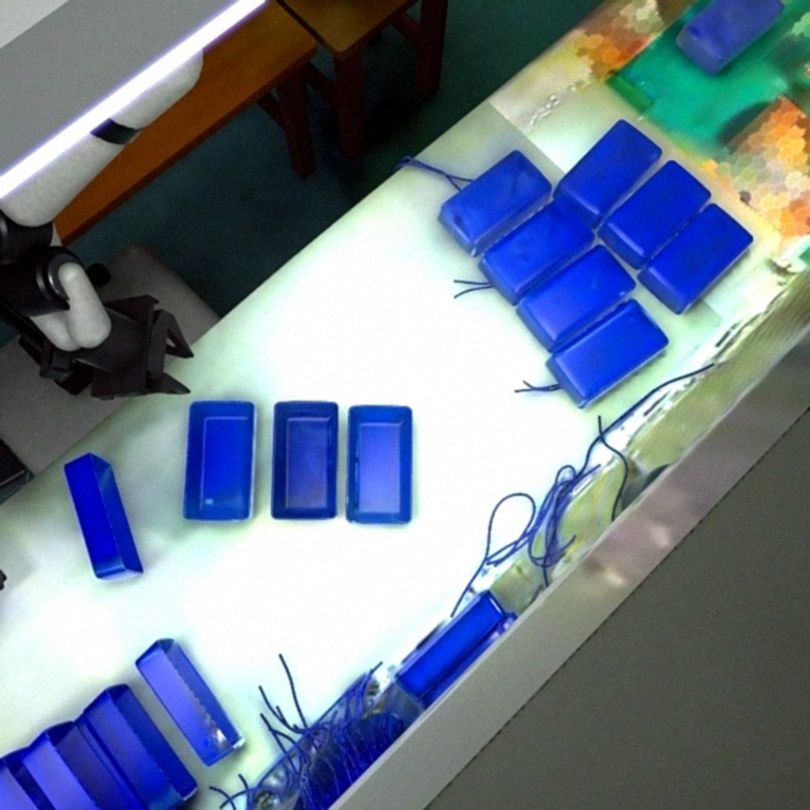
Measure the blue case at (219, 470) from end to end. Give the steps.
Actual span ≈ 14.3 cm
Edges: (217, 520), (222, 400)
Span in the image = sqrt((222 - 217)^2 + (520 - 400)^2) = 120 px
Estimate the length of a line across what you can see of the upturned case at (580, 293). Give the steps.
Actual span ≈ 14.4 cm
Edges: (529, 332), (621, 264)
Span in the image = sqrt((621 - 529)^2 + (332 - 264)^2) = 114 px
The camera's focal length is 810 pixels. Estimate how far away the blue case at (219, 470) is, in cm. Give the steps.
Distance = focal length * actual span / span in the image = 810 * 14.3 / 120 = 96.5 cm
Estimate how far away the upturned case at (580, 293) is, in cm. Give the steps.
Distance = focal length * actual span / span in the image = 810 * 14.4 / 114 = 102.3 cm
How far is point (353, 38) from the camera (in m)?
1.519
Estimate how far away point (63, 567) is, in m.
0.956
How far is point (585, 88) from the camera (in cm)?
113.7
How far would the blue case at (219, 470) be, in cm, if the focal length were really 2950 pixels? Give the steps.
Distance = focal length * actual span / span in the image = 2950 * 14.3 / 120 = 351.5 cm
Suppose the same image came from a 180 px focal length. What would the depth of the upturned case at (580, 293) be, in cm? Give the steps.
Distance = focal length * actual span / span in the image = 180 * 14.4 / 114 = 22.7 cm
